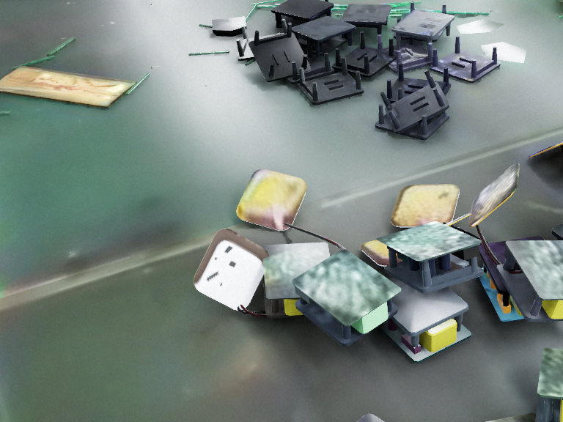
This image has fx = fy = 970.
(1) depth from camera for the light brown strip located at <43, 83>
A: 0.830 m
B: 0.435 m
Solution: A
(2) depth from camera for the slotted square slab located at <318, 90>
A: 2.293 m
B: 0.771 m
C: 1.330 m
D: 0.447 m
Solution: B
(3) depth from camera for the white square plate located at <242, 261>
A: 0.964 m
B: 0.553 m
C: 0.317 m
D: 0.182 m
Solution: B
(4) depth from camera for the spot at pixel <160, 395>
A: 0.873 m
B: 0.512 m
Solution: B
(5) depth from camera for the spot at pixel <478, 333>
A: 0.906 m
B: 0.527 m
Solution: B
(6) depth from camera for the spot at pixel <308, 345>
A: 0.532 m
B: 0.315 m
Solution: A
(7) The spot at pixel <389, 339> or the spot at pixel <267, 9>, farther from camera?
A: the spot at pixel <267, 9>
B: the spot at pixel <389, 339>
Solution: A
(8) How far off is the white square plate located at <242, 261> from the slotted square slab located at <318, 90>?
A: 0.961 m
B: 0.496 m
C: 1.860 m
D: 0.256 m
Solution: D
